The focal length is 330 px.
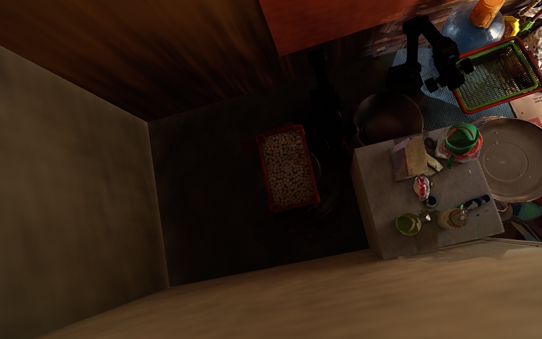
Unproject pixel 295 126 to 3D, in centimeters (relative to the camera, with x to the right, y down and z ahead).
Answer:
(12.5, -22.3, 170.2)

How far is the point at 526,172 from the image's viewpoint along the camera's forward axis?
1.427 metres

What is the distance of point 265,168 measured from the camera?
1749mm

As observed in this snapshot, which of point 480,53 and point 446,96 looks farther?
point 446,96

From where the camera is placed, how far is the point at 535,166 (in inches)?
56.09

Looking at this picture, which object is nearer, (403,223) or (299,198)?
(403,223)

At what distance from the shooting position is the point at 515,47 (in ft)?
4.602

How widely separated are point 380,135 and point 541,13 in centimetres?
94.7

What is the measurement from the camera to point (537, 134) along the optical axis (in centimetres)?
142.8

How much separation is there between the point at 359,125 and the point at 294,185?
56.3 centimetres

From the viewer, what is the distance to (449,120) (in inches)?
73.08

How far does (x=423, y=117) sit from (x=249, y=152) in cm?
102.2

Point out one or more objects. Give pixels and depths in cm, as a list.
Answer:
- cardboard box (410, 162): 116.7 cm
- red plastic basket (456, 95): 139.6 cm
- green plastic basket (524, 62): 137.8 cm

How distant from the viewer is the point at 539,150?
1.433 m

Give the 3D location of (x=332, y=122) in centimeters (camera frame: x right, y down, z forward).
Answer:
(24.7, -19.0, 133.1)

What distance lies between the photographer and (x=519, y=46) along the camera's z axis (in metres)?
1.404

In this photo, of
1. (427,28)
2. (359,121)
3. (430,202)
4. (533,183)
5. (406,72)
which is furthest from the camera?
(359,121)

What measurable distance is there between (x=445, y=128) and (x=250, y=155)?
105.9cm
